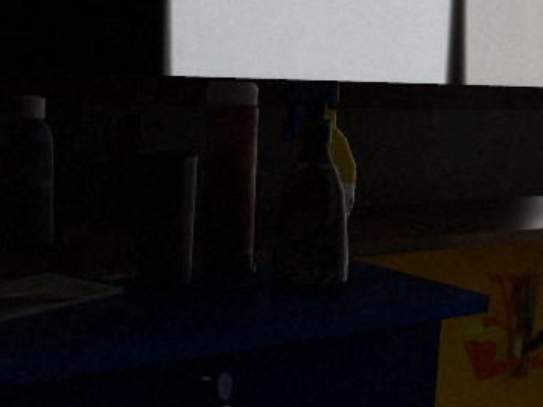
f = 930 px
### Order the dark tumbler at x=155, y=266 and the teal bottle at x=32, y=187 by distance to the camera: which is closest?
the dark tumbler

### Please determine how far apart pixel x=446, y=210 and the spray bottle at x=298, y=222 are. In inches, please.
27.8 in

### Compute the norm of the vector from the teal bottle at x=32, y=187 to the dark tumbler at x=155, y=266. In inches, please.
9.9 in

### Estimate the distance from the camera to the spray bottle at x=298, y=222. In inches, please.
34.2 in

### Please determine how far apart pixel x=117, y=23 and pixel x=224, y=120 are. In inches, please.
15.7 in

